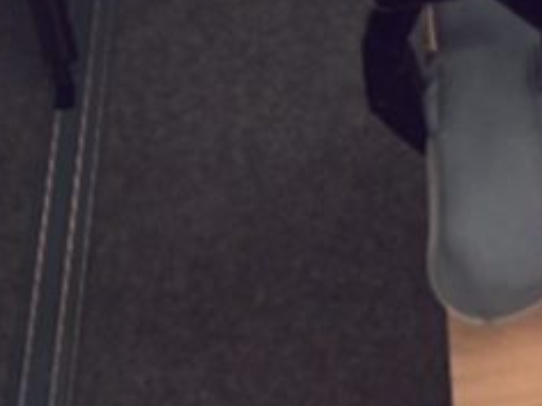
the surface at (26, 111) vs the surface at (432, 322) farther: The surface at (26, 111).
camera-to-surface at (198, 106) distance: 6 feet.
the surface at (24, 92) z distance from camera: 7 feet.
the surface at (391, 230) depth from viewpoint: 6 feet.
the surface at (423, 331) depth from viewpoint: 5 feet.
